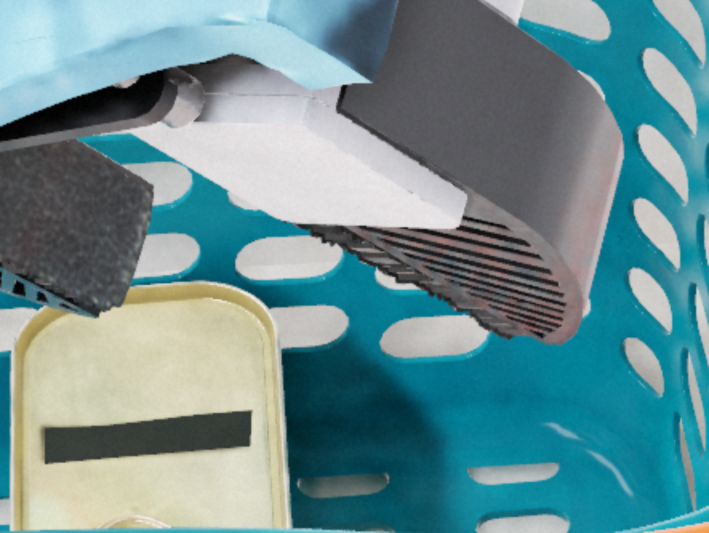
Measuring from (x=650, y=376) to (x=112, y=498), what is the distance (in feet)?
0.470

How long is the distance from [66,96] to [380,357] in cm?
40.2

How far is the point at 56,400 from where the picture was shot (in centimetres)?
81.5

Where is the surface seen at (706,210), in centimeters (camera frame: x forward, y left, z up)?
(78.0, -6.9, 1.1)

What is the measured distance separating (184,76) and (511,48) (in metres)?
0.044

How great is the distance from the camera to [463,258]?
1.674 feet

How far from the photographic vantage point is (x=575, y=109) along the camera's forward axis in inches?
19.48

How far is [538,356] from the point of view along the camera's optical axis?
856 millimetres

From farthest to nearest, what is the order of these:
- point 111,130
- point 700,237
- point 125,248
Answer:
point 700,237 → point 125,248 → point 111,130

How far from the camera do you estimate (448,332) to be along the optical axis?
0.893 meters

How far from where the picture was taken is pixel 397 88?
18.39 inches

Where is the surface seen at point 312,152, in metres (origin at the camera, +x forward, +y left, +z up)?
(0.466, 0.005, 0.013)

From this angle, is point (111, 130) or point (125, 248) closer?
point (111, 130)

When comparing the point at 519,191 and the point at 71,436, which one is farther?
the point at 71,436

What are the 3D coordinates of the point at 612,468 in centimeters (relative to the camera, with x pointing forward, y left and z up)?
(85.5, -5.5, -4.3)

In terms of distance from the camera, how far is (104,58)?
1.475 feet

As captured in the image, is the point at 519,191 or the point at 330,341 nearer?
the point at 519,191

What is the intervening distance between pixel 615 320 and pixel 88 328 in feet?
0.364

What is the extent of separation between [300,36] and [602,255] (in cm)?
39.8

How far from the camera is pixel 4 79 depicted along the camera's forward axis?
45.5cm

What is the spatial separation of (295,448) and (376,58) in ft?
1.381

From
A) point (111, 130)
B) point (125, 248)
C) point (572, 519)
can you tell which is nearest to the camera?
point (111, 130)

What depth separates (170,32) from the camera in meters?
0.445
